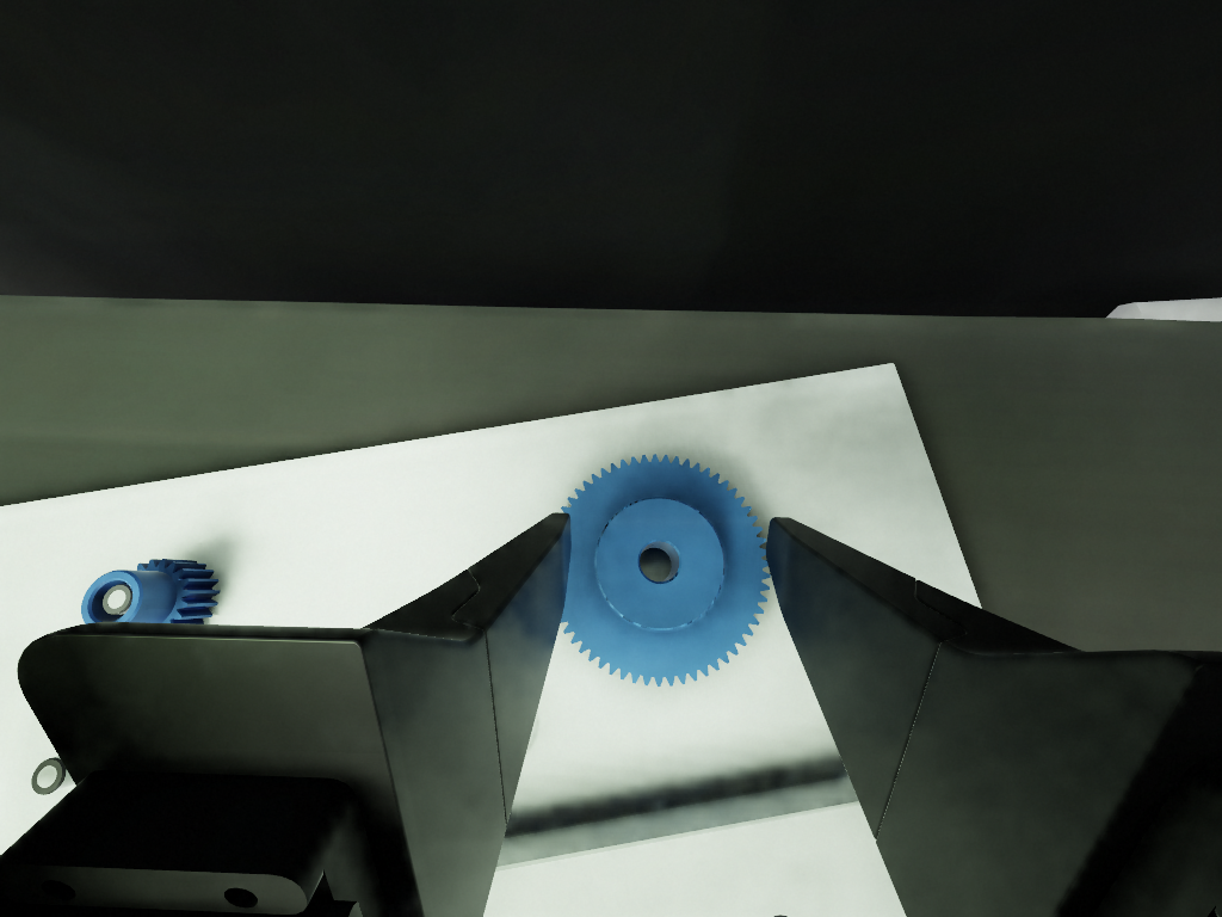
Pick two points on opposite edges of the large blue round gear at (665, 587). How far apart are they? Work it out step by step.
Physical size ≈ 6.0 cm
Endpoints: (665, 455), (665, 679)
Size in pixels = 679 - 455 = 224 px
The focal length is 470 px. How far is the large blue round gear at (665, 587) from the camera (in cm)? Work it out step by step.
Distance = focal length * physical size / size in pixels = 470 * 6.0 / 224 = 12.6 cm
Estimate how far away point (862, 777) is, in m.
0.073
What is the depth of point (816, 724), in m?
0.127
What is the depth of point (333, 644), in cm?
3.5
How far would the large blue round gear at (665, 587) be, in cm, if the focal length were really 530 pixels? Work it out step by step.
Distance = focal length * physical size / size in pixels = 530 * 6.0 / 224 = 14.2 cm
